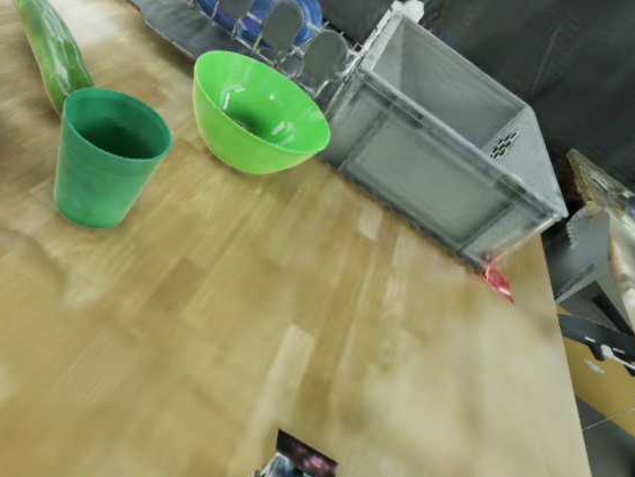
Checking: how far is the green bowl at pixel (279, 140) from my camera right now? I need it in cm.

56.1 cm.

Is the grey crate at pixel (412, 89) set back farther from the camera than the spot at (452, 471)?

Yes.

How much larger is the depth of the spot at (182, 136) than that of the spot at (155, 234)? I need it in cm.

10.7 cm.

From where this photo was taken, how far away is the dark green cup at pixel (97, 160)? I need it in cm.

29.5 cm.

